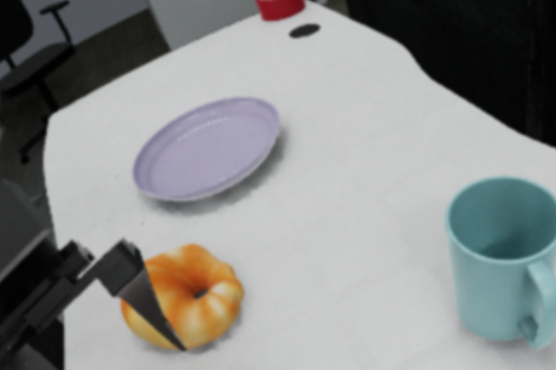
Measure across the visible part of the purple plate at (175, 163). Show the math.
True size ~ 19.6 cm
Edges: (136, 184), (278, 114)
Size in pixels = sqrt((278 - 136)**2 + (184 - 114)**2) = 158 px
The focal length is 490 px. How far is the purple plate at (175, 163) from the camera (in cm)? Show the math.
Distance from the camera = focal length * true size / size in pixels = 490 * 19.6 / 158 = 60.8 cm
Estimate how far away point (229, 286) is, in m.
0.409
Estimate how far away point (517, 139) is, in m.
0.486
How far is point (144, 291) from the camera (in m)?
0.248
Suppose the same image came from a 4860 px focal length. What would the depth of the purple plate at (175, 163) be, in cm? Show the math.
Distance from the camera = focal length * true size / size in pixels = 4860 * 19.6 / 158 = 602.9 cm
